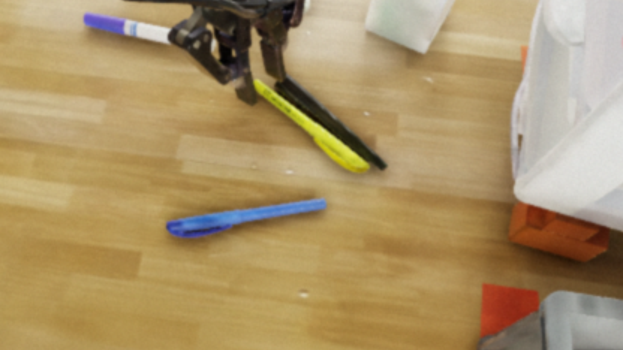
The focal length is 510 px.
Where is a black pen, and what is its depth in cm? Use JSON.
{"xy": [348, 135], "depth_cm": 45.6}
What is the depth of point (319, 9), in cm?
53.2
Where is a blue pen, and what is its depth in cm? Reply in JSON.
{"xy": [258, 213], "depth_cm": 42.8}
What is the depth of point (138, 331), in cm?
40.0
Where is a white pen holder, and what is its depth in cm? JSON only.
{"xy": [412, 11], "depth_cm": 47.0}
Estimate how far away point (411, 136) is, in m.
0.469
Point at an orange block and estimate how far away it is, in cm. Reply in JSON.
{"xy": [526, 228], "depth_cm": 40.0}
